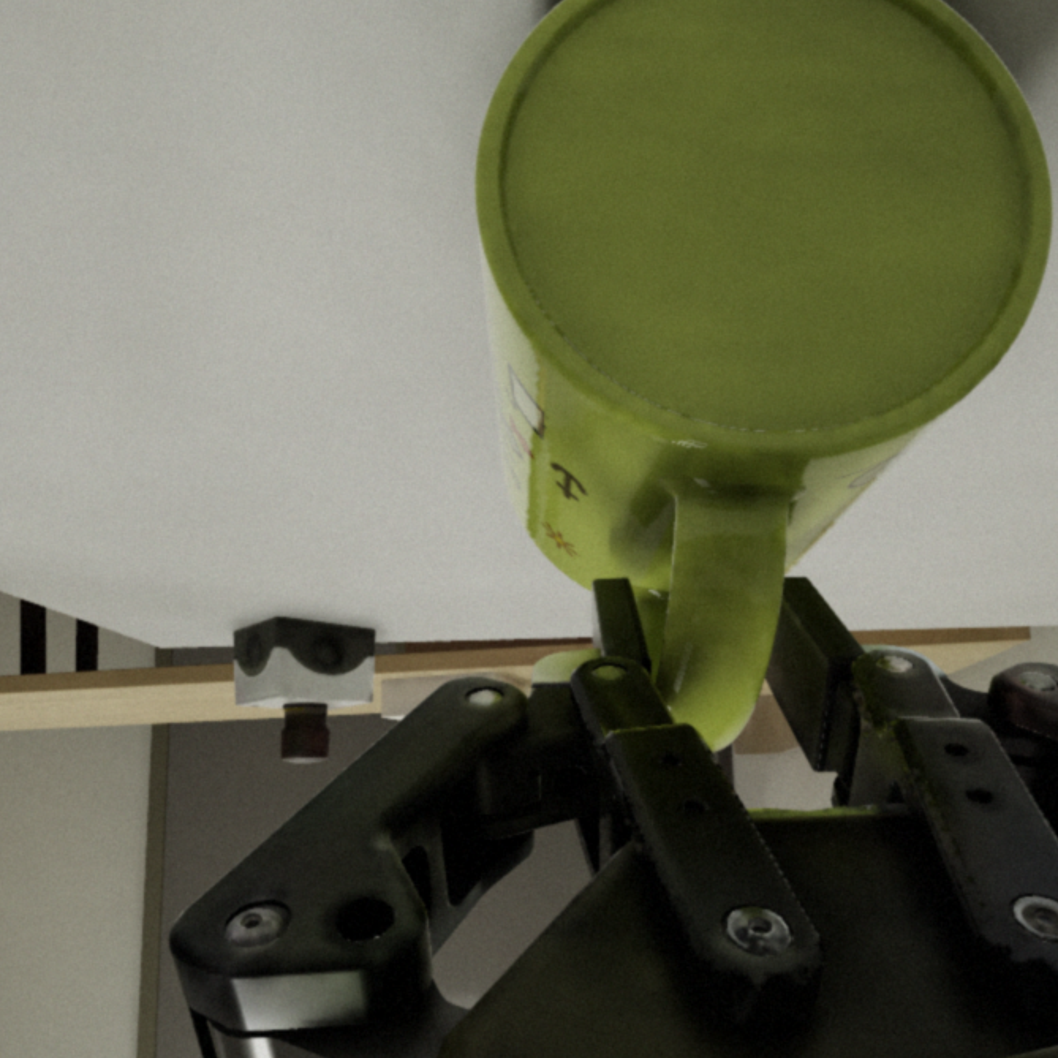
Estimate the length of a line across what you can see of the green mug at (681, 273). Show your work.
Actual span: about 7.7 cm
Edges: (480, 133), (921, 442)
Span in pixels = sqrt((921 - 480)^2 + (442 - 133)^2) = 538 px
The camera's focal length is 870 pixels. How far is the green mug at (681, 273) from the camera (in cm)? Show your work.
Depth = focal length * actual span / span in pixels = 870 * 7.7 / 538 = 12.5 cm
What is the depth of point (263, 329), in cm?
24.1
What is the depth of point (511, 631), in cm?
68.5
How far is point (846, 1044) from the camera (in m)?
0.073
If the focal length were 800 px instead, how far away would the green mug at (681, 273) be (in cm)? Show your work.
Depth = focal length * actual span / span in pixels = 800 * 7.7 / 538 = 11.4 cm
